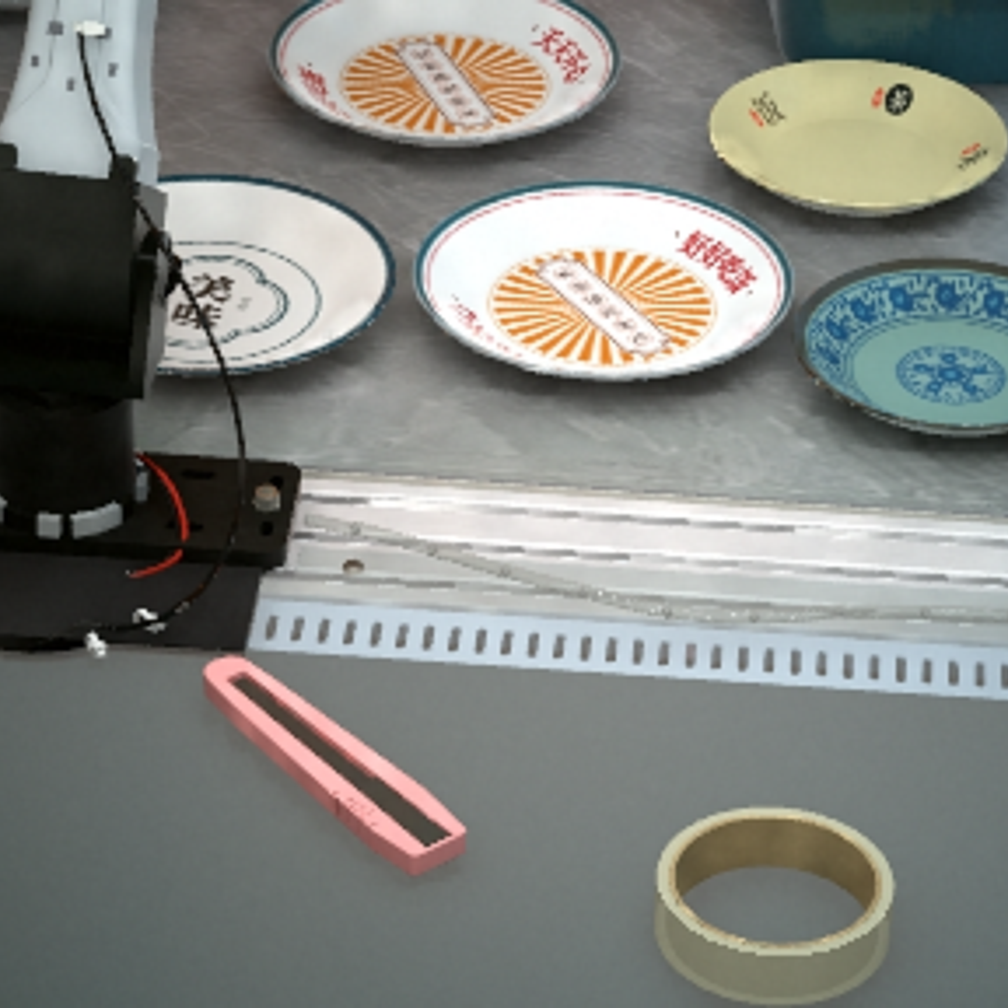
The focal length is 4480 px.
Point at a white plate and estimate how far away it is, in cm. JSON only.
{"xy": [502, 278], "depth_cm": 210.3}
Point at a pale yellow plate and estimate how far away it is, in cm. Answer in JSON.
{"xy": [778, 131], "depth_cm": 223.0}
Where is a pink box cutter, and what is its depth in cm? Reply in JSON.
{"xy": [253, 694], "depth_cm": 181.7}
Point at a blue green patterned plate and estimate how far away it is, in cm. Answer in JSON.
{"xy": [953, 320], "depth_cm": 208.5}
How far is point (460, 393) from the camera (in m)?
2.029
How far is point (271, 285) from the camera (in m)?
2.088
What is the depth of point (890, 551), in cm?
194.3
